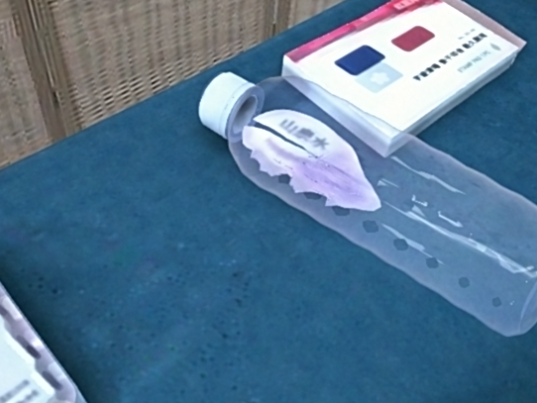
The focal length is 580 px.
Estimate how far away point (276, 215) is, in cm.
29.0
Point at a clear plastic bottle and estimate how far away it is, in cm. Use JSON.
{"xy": [492, 251], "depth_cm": 22.7}
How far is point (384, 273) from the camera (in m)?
0.275
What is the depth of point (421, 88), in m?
0.337
